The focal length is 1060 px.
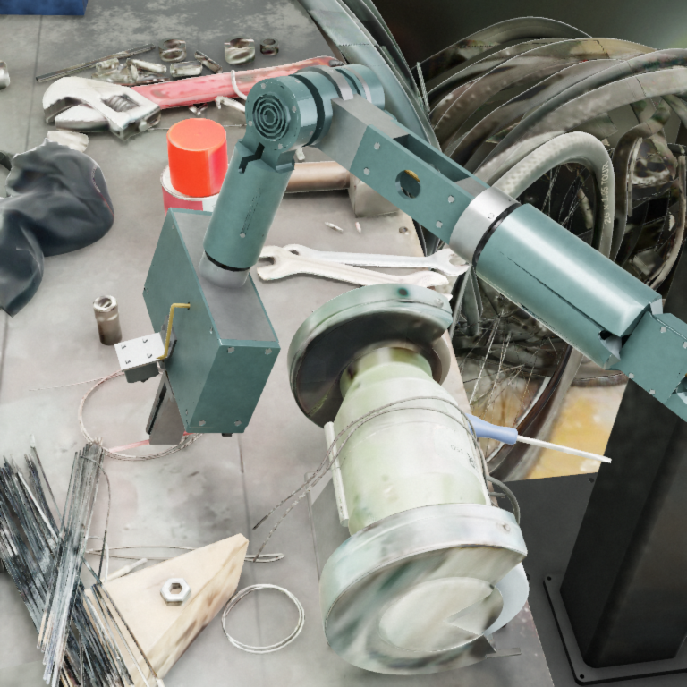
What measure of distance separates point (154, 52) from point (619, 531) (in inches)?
32.90

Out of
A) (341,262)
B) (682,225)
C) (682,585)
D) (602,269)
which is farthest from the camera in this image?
(682,225)

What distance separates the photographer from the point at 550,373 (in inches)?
89.54

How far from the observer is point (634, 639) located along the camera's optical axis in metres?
1.429

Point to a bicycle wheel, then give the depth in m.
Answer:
(572, 142), 1.701 m

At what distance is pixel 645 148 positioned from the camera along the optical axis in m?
2.162

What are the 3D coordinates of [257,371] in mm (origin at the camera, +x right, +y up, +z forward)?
(-58, -19, 706)

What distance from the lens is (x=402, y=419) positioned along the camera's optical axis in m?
0.714

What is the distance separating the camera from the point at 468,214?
622mm

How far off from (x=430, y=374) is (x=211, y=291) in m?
0.181

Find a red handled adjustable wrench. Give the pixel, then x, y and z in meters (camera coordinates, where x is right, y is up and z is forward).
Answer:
(126, 103), at (-0.249, 0.276, 1.215)

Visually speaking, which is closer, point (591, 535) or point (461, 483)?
point (461, 483)

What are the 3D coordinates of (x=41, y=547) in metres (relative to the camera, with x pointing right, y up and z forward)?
(-0.219, -0.148, 0.766)

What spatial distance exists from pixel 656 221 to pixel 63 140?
1.500 meters

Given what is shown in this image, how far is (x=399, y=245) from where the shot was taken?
1079 mm

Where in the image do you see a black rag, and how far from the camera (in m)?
[69, 197], 1.048 m

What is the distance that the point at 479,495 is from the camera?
2.296 ft

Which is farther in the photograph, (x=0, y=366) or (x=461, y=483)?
(x=0, y=366)

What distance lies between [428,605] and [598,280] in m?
0.221

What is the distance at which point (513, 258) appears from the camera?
1.991 feet
